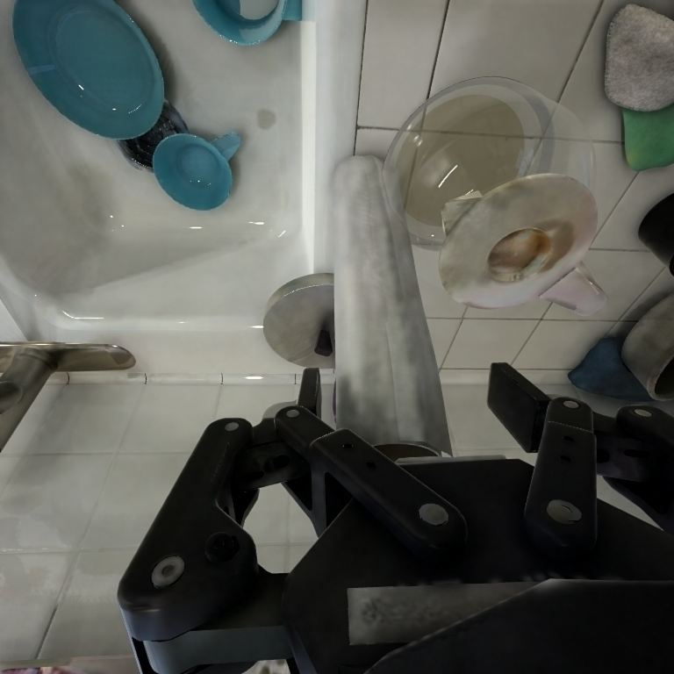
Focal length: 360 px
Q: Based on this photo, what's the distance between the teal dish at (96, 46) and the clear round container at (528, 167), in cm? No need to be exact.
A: 49
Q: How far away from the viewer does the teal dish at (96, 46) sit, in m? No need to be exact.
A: 0.41
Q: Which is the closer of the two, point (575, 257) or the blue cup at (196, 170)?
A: point (575, 257)
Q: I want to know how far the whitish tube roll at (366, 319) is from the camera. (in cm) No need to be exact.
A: 18
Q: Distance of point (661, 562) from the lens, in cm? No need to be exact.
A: 7
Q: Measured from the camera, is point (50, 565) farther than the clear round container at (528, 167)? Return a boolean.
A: True
